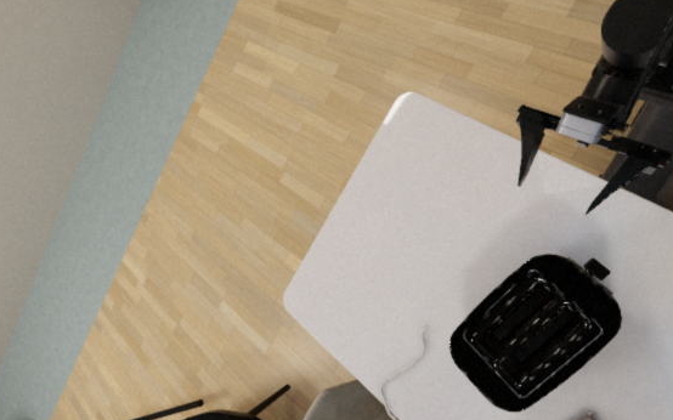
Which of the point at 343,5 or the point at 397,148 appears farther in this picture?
the point at 343,5

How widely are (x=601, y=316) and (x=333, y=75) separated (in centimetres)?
176.3

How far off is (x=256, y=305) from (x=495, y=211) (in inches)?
62.56

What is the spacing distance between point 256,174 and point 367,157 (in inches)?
52.12

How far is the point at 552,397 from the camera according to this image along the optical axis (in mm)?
730

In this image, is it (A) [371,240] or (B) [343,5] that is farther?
(B) [343,5]

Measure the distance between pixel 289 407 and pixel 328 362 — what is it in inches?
13.45

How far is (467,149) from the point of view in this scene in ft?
2.919

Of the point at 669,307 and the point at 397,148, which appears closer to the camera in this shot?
the point at 669,307

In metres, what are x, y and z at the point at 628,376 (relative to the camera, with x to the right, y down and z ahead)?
(0.550, 0.314, 0.672)

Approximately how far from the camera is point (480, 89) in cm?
162.9

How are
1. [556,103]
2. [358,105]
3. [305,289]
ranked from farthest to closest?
[358,105]
[556,103]
[305,289]

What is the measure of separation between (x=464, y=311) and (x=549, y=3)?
1.386m

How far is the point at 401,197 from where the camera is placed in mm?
960

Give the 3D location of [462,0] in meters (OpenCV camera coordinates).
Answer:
(0.568, -0.933, 1.726)

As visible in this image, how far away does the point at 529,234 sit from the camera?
795 mm

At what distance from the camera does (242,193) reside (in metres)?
2.275

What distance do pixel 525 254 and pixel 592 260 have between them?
0.175 metres

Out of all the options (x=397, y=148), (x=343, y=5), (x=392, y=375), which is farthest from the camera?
(x=343, y=5)

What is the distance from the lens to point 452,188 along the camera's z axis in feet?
2.936

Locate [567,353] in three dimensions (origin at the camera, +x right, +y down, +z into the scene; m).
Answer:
(0.377, 0.234, 0.588)

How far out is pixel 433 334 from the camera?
0.871 meters

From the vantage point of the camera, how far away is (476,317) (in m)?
0.662
